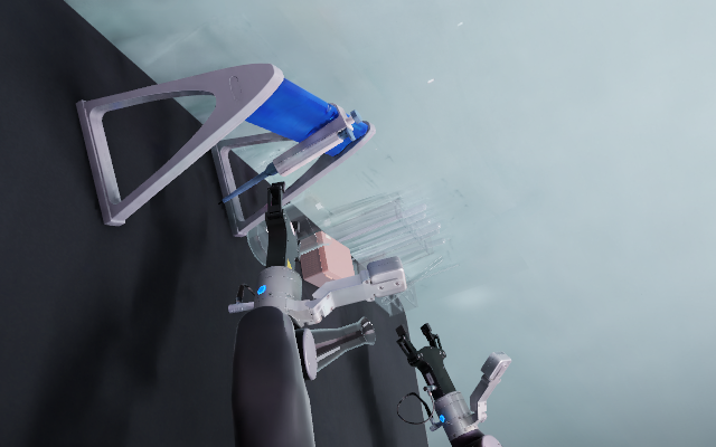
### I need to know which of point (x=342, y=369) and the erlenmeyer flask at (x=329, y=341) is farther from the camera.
Point (x=342, y=369)

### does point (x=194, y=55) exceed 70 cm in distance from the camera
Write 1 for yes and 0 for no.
1

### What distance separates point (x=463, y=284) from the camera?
165 cm

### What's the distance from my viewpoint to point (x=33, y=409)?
63 cm

